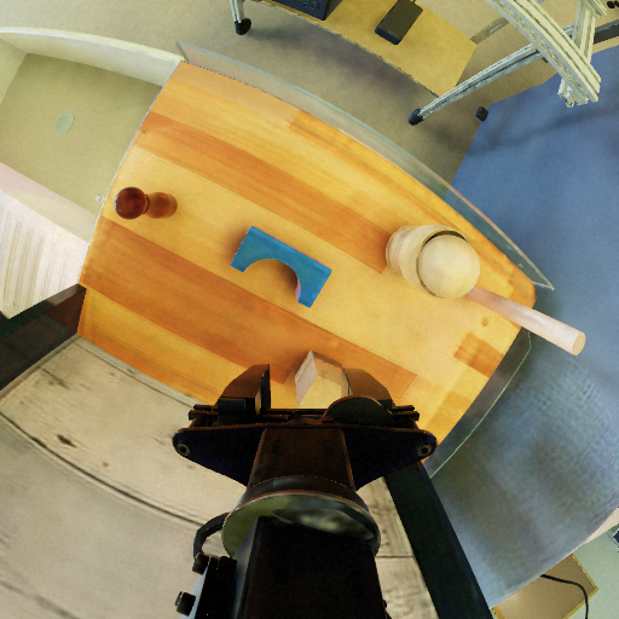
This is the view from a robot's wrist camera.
Operator: So how far away from us is the wooden egg cup at x=406, y=249 in this picture? Answer in a sentence.
Robot: The wooden egg cup at x=406, y=249 has a depth from the camera of 18.3 cm.
Operator: Tell me the distance from the camera to the white cylindrical rod at x=539, y=320. Answer in a sentence.
Robot: The picture puts the white cylindrical rod at x=539, y=320 at a depth of 16.0 cm.
Operator: please estimate depth for the blue arch at x=259, y=249
Answer in a sentence.
Robot: In this image, the depth of the blue arch at x=259, y=249 is roughly 18.7 cm.
Operator: Along the viewing direction, how far away is the dark red wooden skittle at x=127, y=208? Answer in a sentence.
Robot: Seen from the camera, the dark red wooden skittle at x=127, y=208 lies at a depth of 13.1 cm.
Operator: What's the as-the-crow-flies distance from the small block at x=312, y=354 to the blue arch at x=259, y=249? Reply in plain English.
Robot: Straight-line distance, the small block at x=312, y=354 to the blue arch at x=259, y=249: 9.3 cm.
